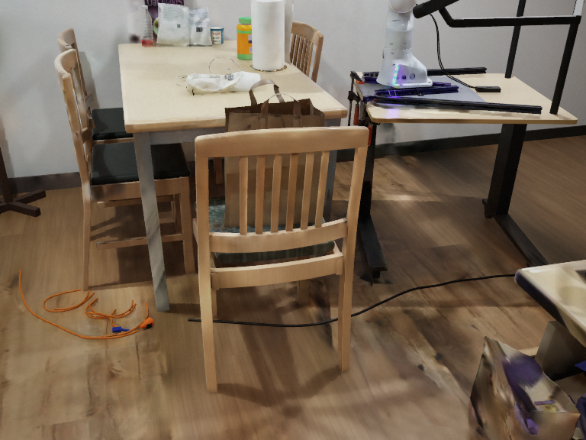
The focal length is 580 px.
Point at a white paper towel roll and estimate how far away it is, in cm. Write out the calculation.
Location: (279, 13)
Edge pixels: (251, 35), (290, 36)
Size in pixels = √((290 - 251)² + (36 - 35)²) = 39 px
Real size ≈ 17.5 cm
Distance from the camera = focal length · real size / size in pixels = 580 · 17.5 / 39 = 260.3 cm
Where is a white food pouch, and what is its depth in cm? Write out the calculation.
Location: (169, 19)
Edge pixels: (172, 4), (172, 47)
Size in pixels = 47 - 4 = 43 px
Real size ≈ 20.4 cm
Distance from the camera = focal length · real size / size in pixels = 580 · 20.4 / 43 = 275.2 cm
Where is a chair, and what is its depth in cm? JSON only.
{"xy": [239, 143], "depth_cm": 145.2}
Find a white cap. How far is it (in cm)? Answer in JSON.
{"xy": [224, 83], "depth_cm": 217.1}
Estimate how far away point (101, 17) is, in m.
2.866
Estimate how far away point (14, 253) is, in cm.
257.9
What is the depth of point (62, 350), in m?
2.017
